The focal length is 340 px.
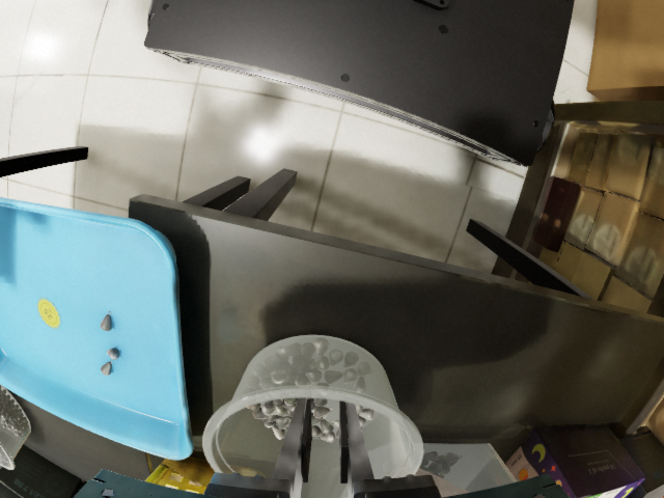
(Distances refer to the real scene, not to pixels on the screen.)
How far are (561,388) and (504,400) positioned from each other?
59 mm

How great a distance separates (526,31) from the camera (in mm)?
329

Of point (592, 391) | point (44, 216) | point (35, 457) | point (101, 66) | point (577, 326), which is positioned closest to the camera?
point (44, 216)

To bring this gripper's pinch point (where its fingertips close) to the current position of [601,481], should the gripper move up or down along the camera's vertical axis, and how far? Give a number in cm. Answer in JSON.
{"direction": "down", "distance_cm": 11.0}

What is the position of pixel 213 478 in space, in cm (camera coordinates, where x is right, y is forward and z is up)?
(-3.9, 8.8, -7.6)

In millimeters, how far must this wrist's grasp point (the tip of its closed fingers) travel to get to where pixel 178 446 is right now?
139

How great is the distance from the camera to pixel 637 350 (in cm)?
21.5

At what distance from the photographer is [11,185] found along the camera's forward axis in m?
0.645

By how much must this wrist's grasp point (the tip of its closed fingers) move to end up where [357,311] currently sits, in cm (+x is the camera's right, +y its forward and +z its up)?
(1.8, 3.1, 5.2)

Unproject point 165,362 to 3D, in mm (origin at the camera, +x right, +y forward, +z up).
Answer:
(-115, 204, -79)

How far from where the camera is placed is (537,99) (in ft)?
1.183

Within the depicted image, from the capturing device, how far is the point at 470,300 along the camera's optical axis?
19.2 centimetres

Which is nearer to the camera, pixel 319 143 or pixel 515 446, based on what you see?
pixel 515 446

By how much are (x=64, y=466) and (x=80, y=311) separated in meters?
0.313

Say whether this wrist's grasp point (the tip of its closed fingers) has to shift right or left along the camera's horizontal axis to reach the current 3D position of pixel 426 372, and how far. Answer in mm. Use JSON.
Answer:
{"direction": "right", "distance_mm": 67}

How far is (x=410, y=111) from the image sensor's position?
372 mm

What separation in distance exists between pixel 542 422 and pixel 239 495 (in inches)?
11.08

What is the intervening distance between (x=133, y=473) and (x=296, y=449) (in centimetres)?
30.1

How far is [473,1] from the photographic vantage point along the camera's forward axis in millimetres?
320

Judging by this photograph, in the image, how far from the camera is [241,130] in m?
0.630

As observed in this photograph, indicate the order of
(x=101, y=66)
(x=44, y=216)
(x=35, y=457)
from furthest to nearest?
(x=101, y=66), (x=35, y=457), (x=44, y=216)

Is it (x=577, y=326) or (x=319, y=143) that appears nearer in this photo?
(x=577, y=326)

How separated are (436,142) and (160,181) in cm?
59.3

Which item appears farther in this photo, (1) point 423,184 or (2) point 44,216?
(1) point 423,184

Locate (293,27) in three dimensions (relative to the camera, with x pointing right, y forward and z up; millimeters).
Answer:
(-46, 337, 263)

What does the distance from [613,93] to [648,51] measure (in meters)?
0.149

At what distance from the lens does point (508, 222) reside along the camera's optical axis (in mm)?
693
